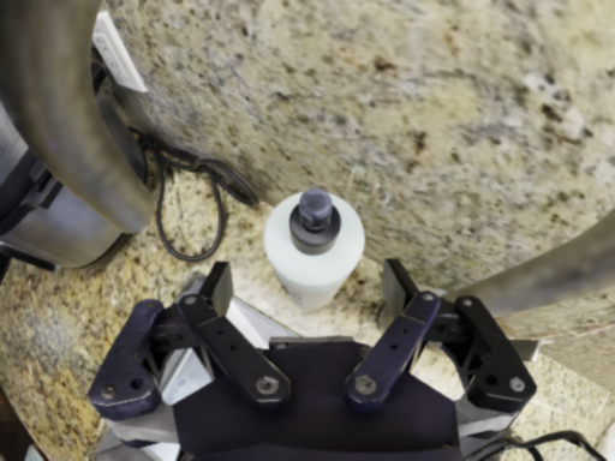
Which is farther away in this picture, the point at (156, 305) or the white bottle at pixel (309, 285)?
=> the white bottle at pixel (309, 285)
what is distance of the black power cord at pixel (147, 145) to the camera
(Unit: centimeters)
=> 38.4 centimeters
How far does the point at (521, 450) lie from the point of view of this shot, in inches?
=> 8.8 inches
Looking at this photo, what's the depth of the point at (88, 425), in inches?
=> 9.4 inches
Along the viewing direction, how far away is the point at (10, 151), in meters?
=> 0.130 meters
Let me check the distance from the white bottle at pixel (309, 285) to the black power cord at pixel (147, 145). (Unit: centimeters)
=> 39.2 centimeters
